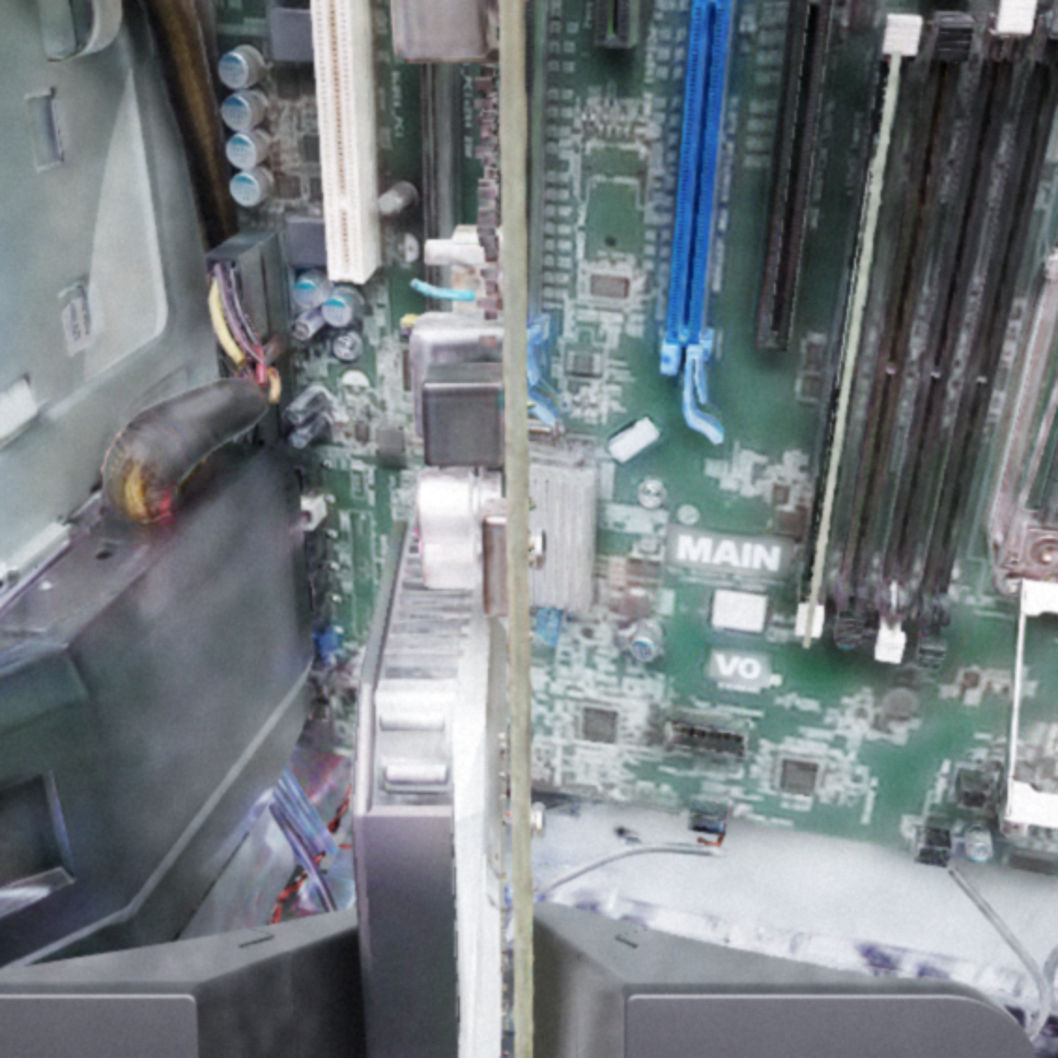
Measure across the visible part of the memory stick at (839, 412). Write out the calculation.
True size ≈ 13.3 cm
Endpoints: (803, 646), (897, 41)
Apparent size = √((897 - 803)² + (646 - 41)²) = 612 px
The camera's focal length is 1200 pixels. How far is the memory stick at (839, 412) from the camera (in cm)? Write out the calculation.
Depth = focal length × true size / apparent size = 1200 × 13.3 / 612 = 26.1 cm
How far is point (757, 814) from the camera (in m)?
0.357
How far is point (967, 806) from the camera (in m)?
0.328
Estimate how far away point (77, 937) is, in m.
0.254
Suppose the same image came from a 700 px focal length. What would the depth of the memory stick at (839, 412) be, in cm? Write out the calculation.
Depth = focal length × true size / apparent size = 700 × 13.3 / 612 = 15.2 cm
